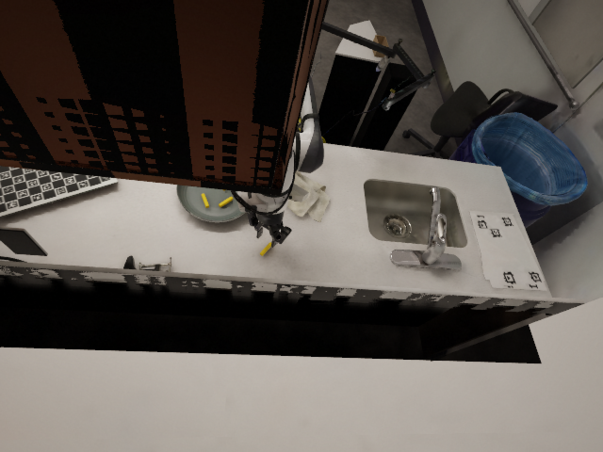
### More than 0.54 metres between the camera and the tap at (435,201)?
yes

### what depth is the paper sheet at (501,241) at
roughly 1.29 metres

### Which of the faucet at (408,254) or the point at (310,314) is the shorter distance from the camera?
the faucet at (408,254)

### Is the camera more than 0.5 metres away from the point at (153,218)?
yes

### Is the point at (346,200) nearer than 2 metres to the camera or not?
yes

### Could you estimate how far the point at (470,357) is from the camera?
roughly 1.96 metres

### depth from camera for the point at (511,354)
roughly 2.01 metres

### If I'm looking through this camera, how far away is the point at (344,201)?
roughly 1.25 metres

